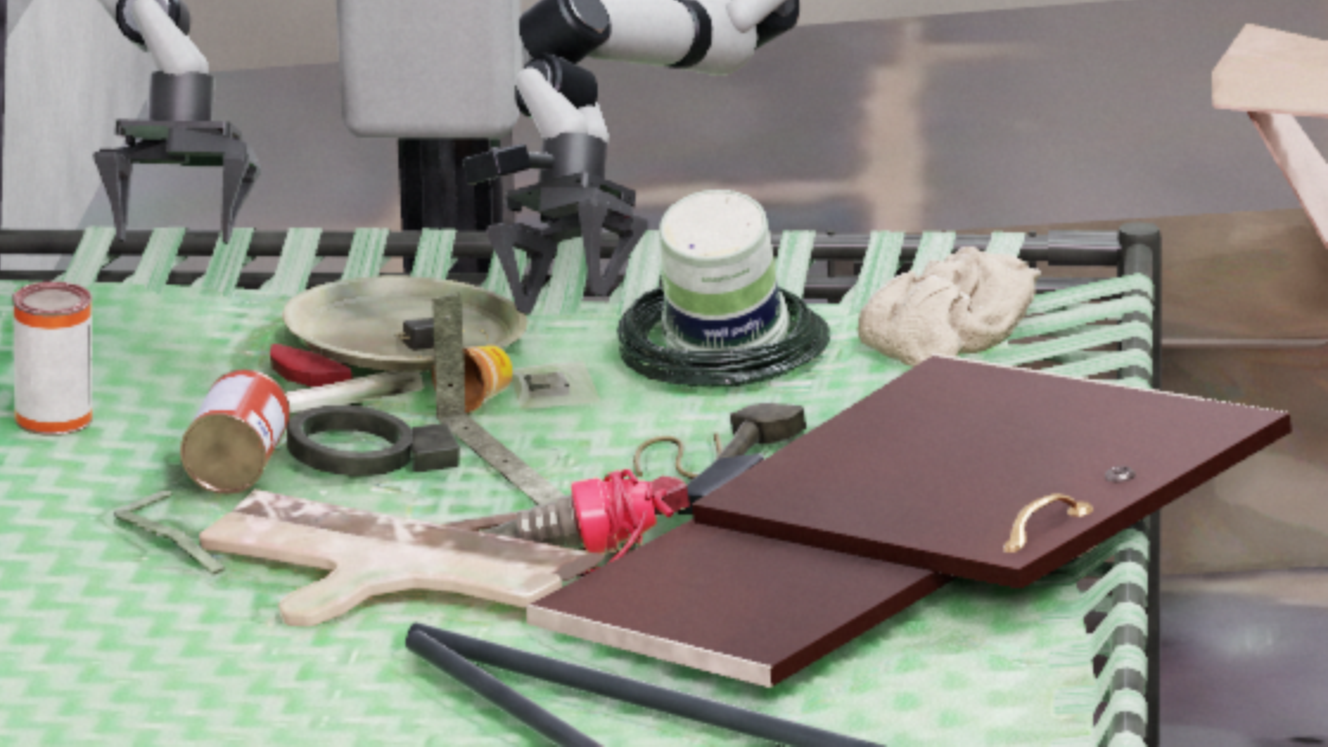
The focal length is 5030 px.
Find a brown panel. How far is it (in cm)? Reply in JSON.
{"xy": [681, 620], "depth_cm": 393.1}
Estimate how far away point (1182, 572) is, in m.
5.219
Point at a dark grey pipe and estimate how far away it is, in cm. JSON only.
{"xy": [418, 648], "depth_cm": 392.9}
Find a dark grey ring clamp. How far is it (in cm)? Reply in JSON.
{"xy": [416, 444], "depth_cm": 431.8}
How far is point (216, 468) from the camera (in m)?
4.260
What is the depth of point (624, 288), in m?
4.648
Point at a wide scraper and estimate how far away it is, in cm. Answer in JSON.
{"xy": [470, 563], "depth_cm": 407.4}
